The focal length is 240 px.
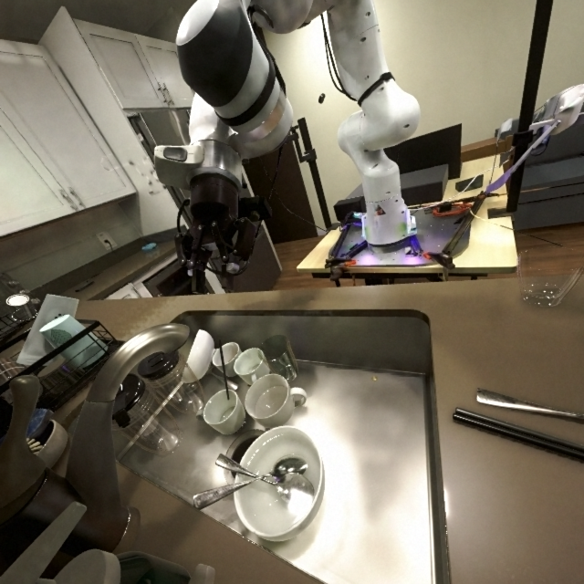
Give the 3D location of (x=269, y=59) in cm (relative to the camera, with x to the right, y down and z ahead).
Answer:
(-3.0, -30.9, 31.3)

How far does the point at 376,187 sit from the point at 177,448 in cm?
90.4

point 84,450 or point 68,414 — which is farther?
point 68,414

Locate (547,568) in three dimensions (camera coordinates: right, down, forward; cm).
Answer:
(20.0, 21.7, 18.4)

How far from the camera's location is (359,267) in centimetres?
82.2

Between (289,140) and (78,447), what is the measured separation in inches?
42.30

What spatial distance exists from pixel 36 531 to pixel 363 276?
2.793ft

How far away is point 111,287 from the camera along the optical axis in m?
1.423

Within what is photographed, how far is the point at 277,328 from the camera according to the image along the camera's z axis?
0.668 m

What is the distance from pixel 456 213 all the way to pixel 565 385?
2.529ft

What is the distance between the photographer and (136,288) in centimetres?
159.9

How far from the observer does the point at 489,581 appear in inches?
7.38

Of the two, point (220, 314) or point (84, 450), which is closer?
point (84, 450)

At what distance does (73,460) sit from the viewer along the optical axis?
0.846 feet

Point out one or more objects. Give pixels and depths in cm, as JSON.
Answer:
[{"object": "white bowl", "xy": [292, 505], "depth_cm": 37.8}, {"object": "cabinet door", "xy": [71, 166], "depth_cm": 155.0}]

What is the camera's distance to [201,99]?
1.225 ft

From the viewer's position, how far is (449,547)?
20.8 cm

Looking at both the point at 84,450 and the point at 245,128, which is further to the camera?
the point at 245,128
